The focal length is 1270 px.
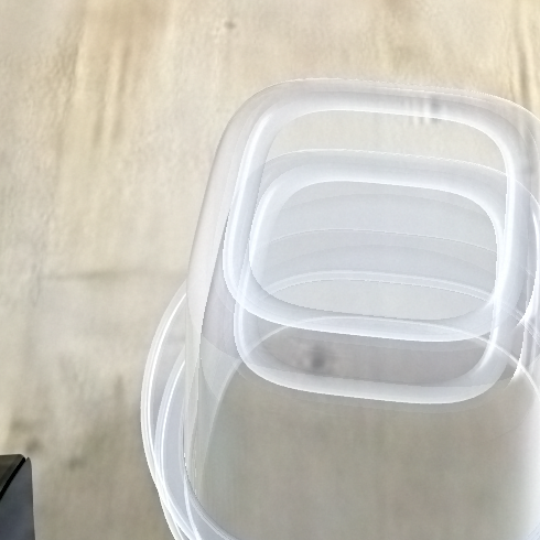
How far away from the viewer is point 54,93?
0.28 m

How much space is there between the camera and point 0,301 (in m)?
0.26

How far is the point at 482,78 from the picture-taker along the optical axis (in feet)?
0.92

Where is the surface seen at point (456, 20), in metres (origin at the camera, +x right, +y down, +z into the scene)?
(0.043, -0.058, 0.290)

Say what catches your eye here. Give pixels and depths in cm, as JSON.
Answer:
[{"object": "small clear plastic container", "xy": [402, 217], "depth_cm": 16.2}]

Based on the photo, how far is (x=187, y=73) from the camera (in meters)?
0.29

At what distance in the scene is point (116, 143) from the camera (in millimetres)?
276

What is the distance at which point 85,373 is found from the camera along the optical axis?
245mm

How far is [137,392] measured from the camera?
24.2 centimetres

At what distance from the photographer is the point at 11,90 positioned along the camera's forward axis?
28.6cm

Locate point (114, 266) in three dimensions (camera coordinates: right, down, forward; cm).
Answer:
(-3.1, -0.1, 25.8)

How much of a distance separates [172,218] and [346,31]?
64 mm
